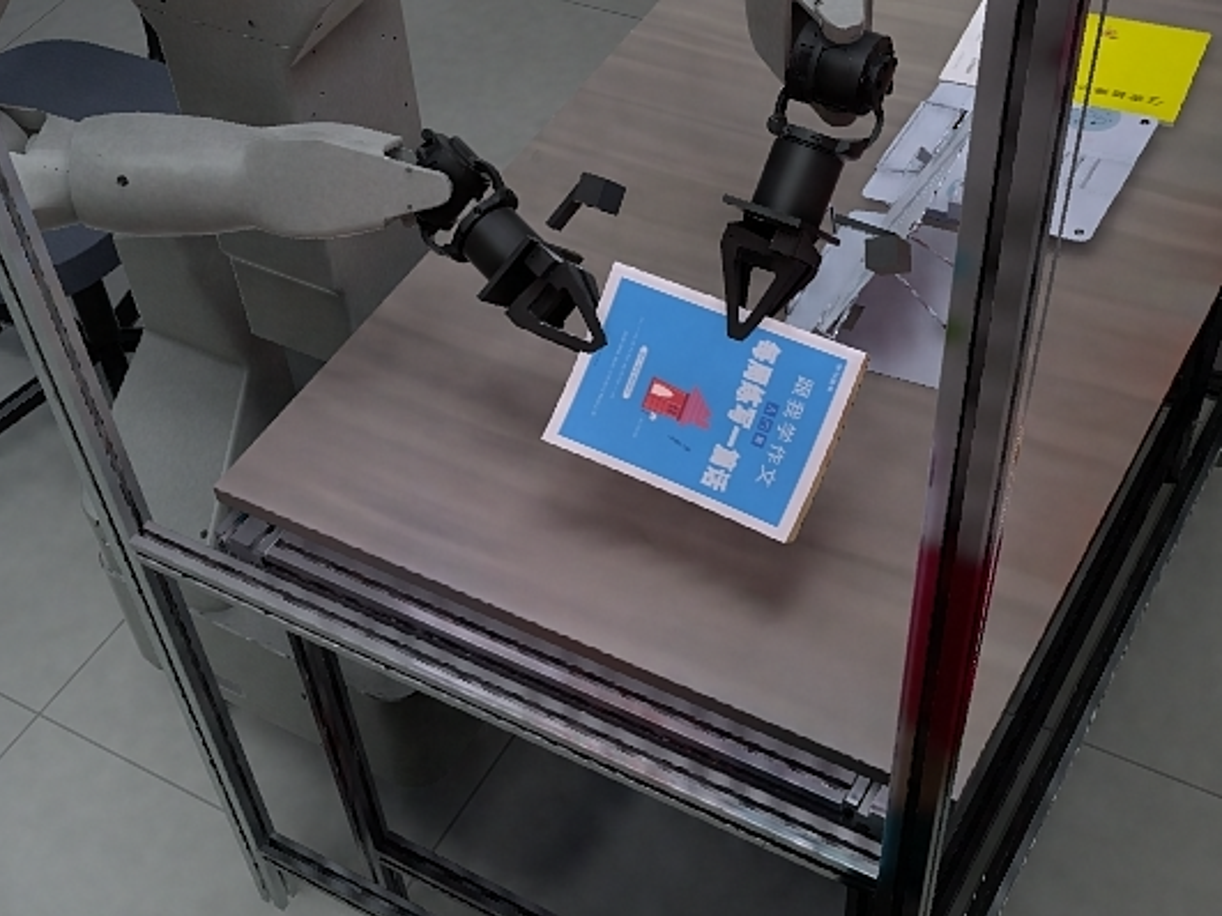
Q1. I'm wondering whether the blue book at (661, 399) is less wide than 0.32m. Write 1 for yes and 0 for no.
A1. 1

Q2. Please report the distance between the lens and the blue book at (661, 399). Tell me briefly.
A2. About 1.36m.

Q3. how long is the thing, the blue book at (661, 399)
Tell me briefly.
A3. About 0.21m, I think.

